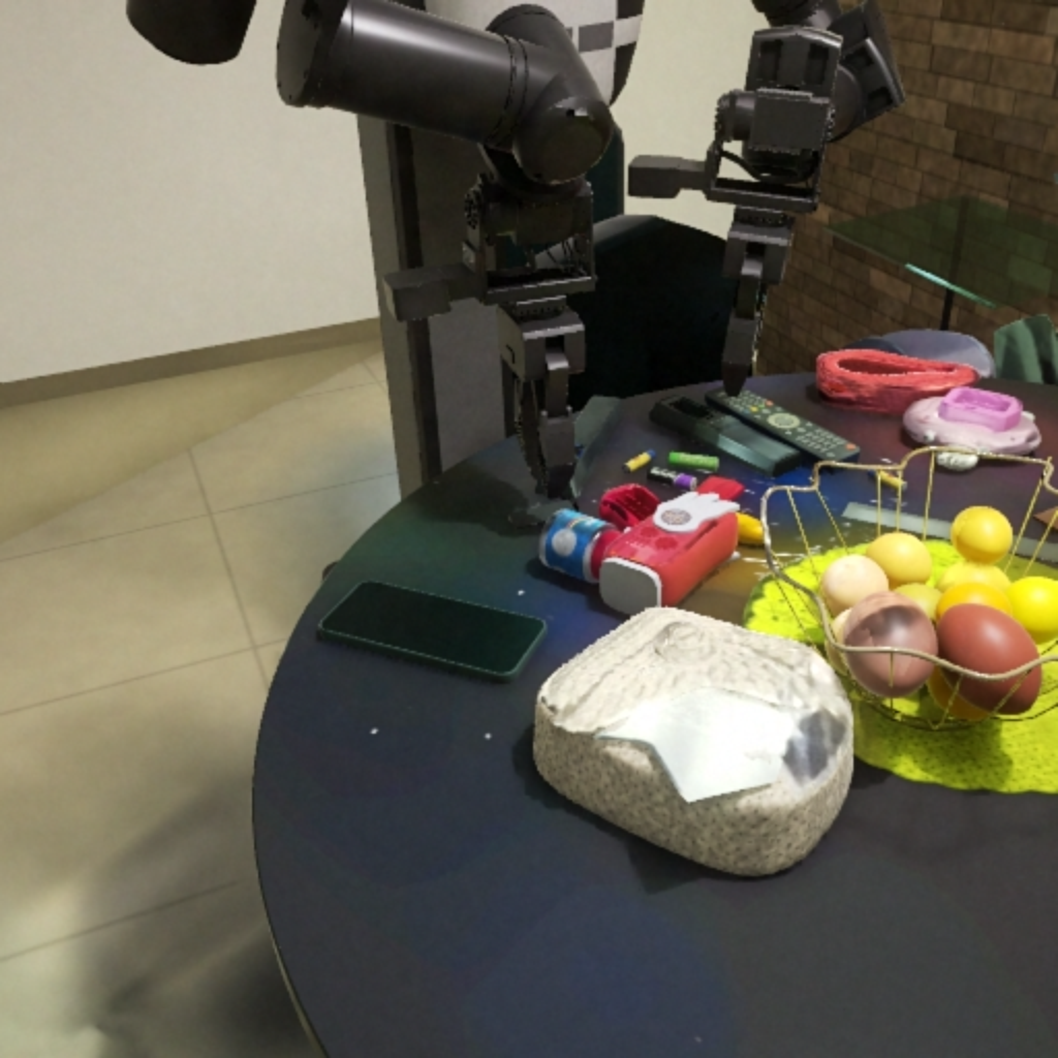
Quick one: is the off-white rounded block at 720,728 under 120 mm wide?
No.

